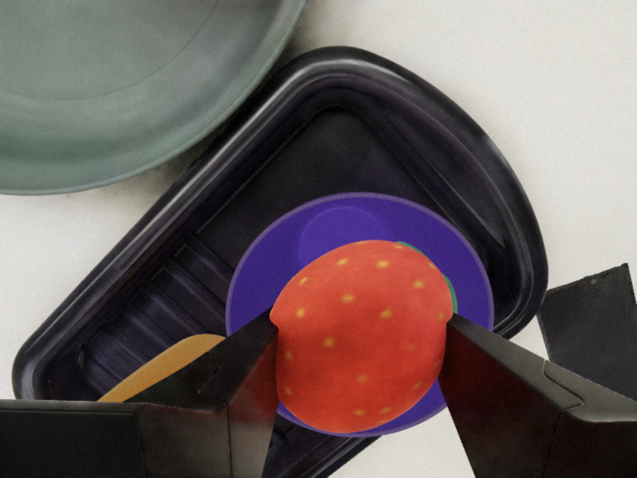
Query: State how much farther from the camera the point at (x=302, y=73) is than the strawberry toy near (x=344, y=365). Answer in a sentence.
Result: Seen from the camera, the point at (x=302, y=73) lies further off than the strawberry toy near (x=344, y=365) by about 6.3 cm.
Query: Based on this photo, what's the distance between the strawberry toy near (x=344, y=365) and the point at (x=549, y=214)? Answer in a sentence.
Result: The 3D distance between the strawberry toy near (x=344, y=365) and the point at (x=549, y=214) comes to 15.6 cm.
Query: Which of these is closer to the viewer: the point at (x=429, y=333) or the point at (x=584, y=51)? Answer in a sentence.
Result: Looking at the point at (x=429, y=333) and the point at (x=584, y=51), what sits nearer the lens is the point at (x=429, y=333).
